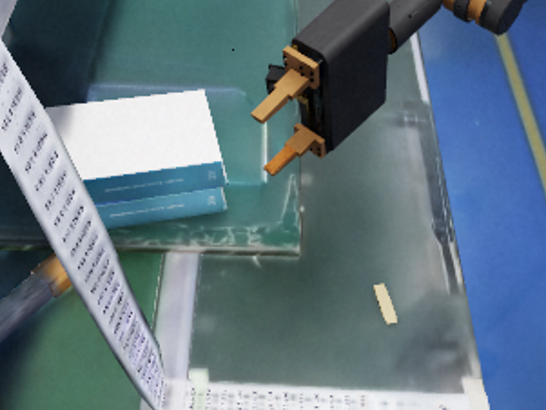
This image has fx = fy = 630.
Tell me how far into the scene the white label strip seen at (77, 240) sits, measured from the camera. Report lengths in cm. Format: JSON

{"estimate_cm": 36.2}

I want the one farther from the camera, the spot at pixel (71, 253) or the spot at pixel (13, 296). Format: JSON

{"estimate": "spot at pixel (13, 296)"}

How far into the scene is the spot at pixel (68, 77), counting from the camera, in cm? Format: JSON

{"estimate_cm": 85.6}

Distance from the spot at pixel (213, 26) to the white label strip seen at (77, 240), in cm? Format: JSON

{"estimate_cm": 64.1}

